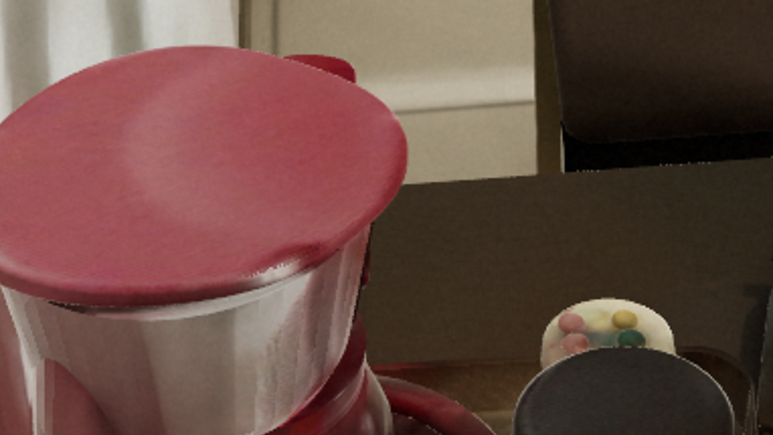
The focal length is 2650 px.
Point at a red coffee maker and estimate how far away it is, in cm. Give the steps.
Pixel: (138, 239)
Endpoints: (12, 317), (384, 210)
Span in the image = sqrt((384 - 12)^2 + (317 - 210)^2) = 387 px
Actual span: about 15.5 cm
Distance = focal length * actual span / span in the image = 2650 * 15.5 / 387 = 106.1 cm
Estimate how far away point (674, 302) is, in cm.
134.2
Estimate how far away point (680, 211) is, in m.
1.392
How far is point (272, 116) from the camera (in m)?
1.090
